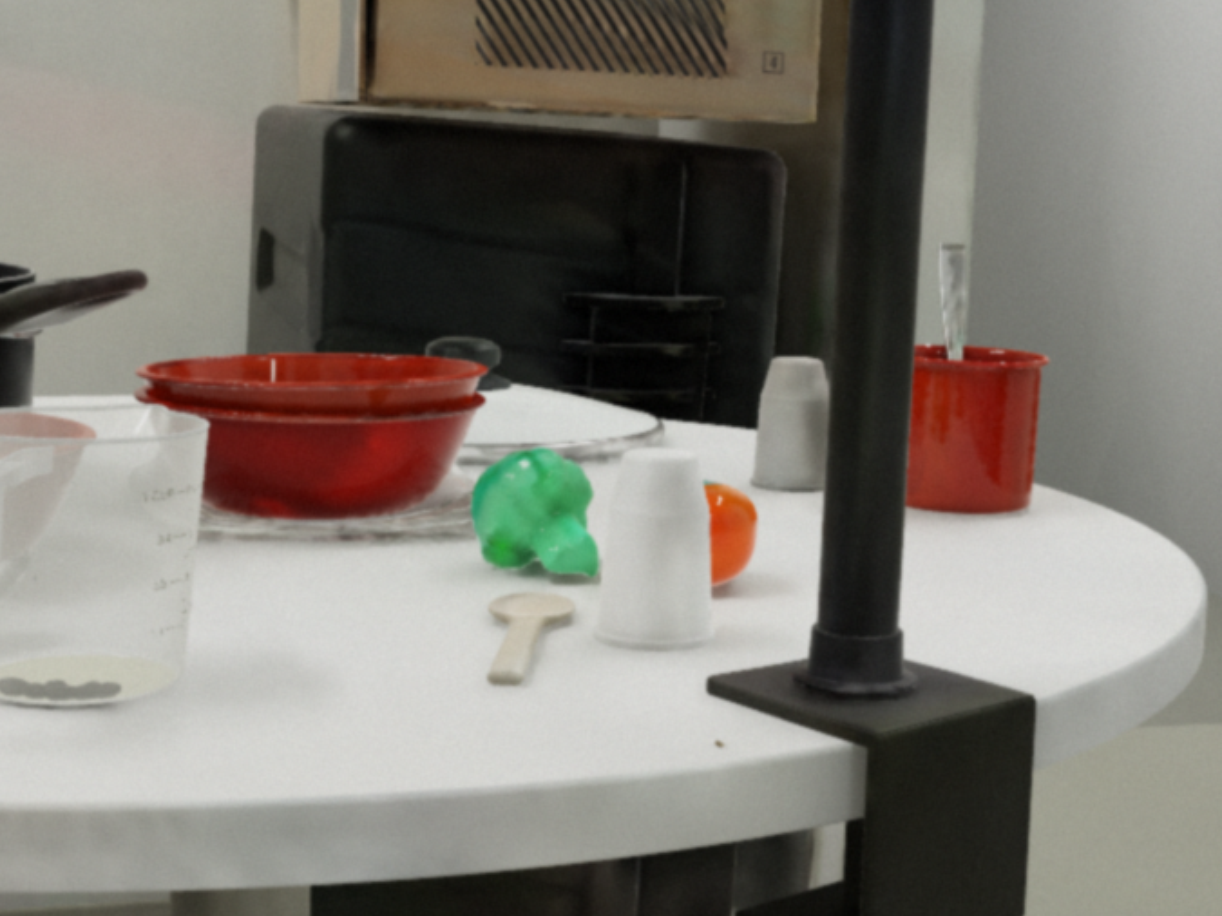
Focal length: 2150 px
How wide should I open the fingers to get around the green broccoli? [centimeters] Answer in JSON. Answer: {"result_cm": 4.9}
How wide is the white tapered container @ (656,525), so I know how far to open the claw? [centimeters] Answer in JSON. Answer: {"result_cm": 3.9}
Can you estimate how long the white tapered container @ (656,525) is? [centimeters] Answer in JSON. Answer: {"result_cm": 7.5}
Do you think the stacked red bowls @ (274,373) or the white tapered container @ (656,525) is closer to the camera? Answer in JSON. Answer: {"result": "white tapered container"}
